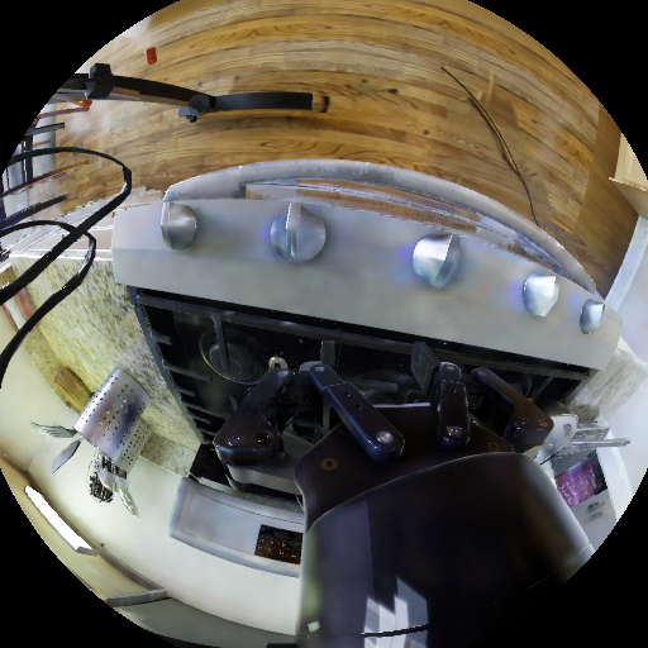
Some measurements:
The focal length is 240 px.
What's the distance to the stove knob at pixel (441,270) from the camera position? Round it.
17 centimeters

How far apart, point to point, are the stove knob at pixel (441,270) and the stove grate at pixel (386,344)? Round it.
9 centimeters

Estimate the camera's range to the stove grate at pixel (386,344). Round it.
23 centimeters

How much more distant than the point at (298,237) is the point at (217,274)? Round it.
4 centimeters

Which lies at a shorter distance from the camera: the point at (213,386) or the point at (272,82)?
The point at (213,386)

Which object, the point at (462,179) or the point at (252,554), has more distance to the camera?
The point at (462,179)

